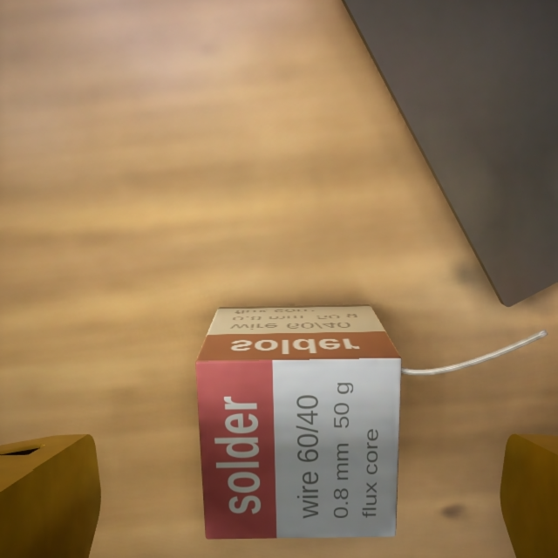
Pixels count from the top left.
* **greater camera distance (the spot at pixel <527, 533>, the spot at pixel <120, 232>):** the spot at pixel <120, 232>
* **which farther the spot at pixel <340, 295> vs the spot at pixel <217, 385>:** the spot at pixel <340, 295>
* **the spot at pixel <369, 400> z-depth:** 9 cm
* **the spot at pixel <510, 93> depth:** 11 cm
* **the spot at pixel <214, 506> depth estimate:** 10 cm
